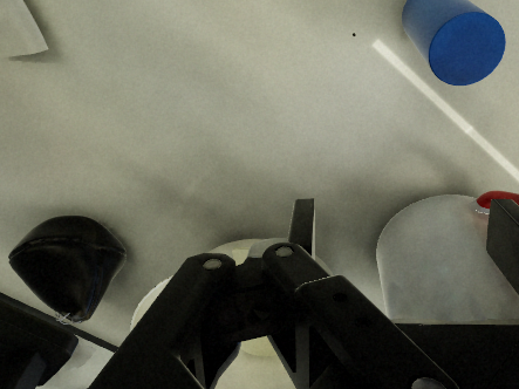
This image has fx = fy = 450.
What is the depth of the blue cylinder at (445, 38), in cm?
16.4
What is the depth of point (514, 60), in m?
0.238
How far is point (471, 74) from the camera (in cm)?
18.0
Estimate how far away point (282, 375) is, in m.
0.328
